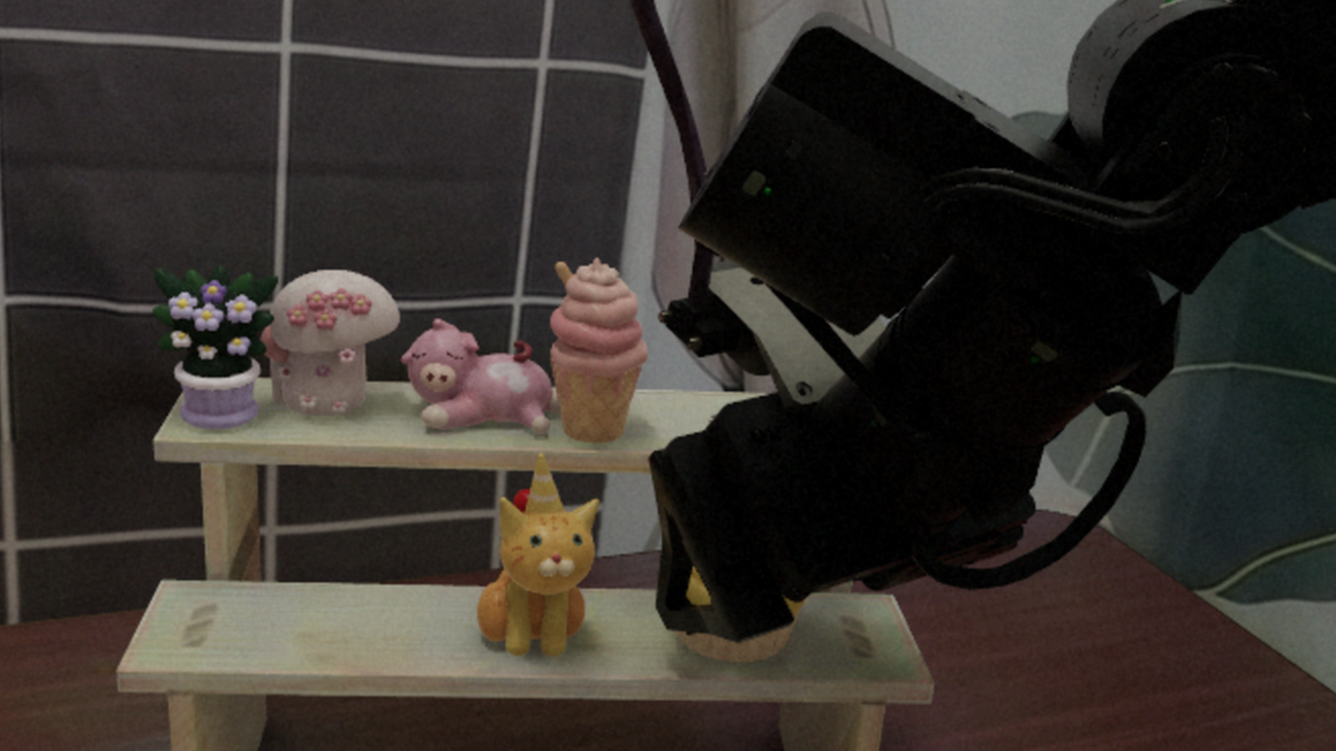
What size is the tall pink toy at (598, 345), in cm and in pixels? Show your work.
Physical size ≈ 7.2 cm
Endpoints: (598, 258), (598, 441)
Size in pixels = 441 - 258 = 183 px
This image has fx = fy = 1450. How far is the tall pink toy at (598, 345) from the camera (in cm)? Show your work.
Distance from the camera = focal length × physical size / size in pixels = 1450 × 7.2 / 183 = 57.0 cm
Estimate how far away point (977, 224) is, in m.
0.381
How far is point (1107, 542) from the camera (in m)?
0.894
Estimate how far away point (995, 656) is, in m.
0.760
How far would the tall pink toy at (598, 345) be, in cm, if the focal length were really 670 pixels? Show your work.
Distance from the camera = focal length × physical size / size in pixels = 670 × 7.2 / 183 = 26.4 cm
